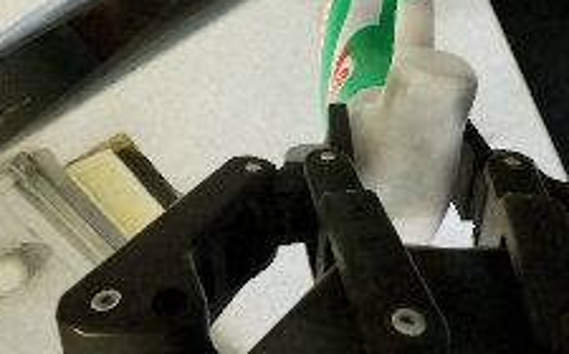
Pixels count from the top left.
Query: How far off is pixel (125,271) from whoever took this picture? A rough figure will do.
Result: It's about 0.09 metres away.
Query: How far off is pixel (56,241) from whoever took this picture? A rough figure will do.
Result: It's about 0.56 metres away.
Query: Which of these two is further from the camera: pixel (216,307), pixel (537,254)?
Result: Pixel (216,307) sits farther back.
Query: camera to pixel (398,168) distance pls
A rough figure will do.
Result: About 0.13 metres.
Query: closer to camera: pixel (185,226) or pixel (130,109)?
Result: The nearer one is pixel (185,226).
Query: What is the true 3D distance from pixel (398,168) to pixel (185,226)? A rough figure will do.
Result: 0.06 metres
Query: I want to know how far pixel (125,271) is from pixel (56,241). A rough figure will do.
Result: Straight line: 0.53 metres.
